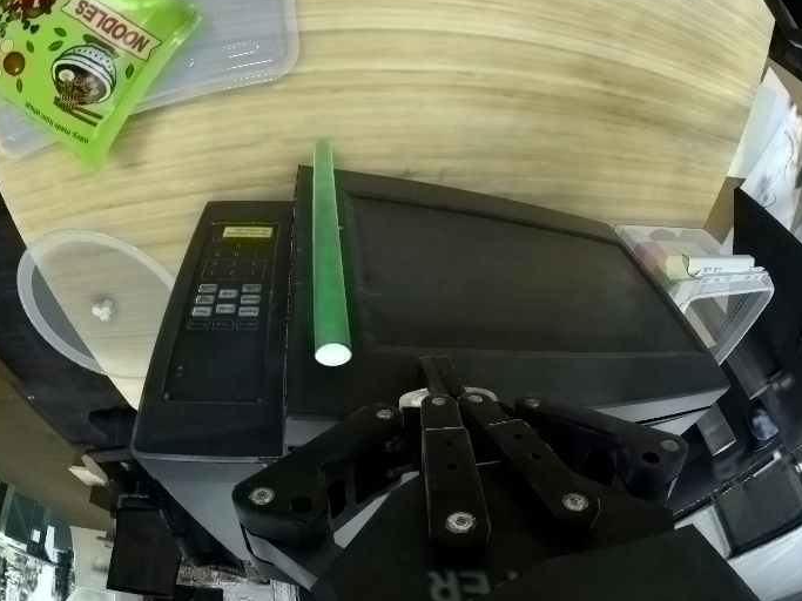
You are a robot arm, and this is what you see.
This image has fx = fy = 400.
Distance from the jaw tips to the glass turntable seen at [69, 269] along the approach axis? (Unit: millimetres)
212 millimetres
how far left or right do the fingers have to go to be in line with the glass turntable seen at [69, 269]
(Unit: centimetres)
35.5 centimetres left
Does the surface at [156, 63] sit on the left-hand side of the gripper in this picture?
yes
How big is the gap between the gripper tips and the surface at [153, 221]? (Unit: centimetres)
32.5 centimetres
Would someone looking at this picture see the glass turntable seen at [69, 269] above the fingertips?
yes
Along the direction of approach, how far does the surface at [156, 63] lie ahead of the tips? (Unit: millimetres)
113 millimetres
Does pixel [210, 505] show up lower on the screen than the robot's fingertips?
yes
